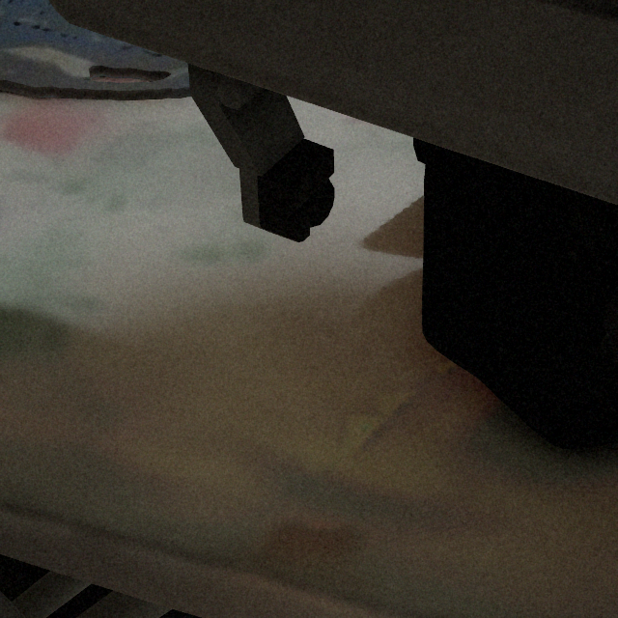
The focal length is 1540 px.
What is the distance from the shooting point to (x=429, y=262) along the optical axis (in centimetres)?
36.4

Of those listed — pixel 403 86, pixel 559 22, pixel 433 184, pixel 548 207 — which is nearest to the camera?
pixel 559 22

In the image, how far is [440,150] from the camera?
1.196 ft

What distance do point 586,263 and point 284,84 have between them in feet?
0.247

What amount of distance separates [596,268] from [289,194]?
0.070m

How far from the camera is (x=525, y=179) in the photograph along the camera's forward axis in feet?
1.103

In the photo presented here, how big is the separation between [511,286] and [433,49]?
74mm

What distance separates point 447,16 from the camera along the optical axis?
0.918 feet

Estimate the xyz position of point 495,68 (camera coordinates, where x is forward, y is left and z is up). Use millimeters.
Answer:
(280, -34, 44)

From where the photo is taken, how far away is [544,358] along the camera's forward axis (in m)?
0.340

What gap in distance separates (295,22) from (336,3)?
0.011 metres

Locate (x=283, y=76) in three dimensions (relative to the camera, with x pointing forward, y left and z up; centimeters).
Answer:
(31.0, 0.5, 4.7)

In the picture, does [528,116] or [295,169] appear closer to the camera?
[528,116]

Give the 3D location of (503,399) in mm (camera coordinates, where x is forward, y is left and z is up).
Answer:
(346, -44, -20)

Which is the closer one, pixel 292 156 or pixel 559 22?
pixel 559 22

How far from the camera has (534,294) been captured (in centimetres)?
33.8

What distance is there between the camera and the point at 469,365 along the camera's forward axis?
350 millimetres

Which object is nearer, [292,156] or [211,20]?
[211,20]

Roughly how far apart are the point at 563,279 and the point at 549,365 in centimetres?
2.2

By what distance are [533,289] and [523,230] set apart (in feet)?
0.043

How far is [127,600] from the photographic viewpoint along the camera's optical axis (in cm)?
59.6

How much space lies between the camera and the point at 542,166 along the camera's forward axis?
0.288 meters

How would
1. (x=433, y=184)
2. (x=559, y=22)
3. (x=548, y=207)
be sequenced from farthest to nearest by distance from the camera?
(x=433, y=184) → (x=548, y=207) → (x=559, y=22)
